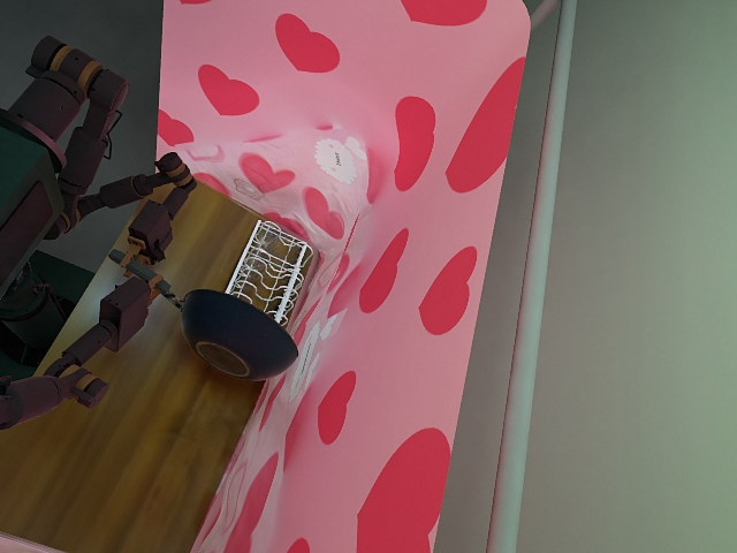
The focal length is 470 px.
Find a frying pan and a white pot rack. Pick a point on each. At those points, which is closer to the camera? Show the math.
Frying pan: at (206, 328), depth ~ 101.7 cm
White pot rack: at (291, 282), depth ~ 145.0 cm
Depths: 101.7 < 145.0
Answer: frying pan
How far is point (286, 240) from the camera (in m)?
1.531
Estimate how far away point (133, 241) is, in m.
1.060
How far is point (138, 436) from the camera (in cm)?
118.5
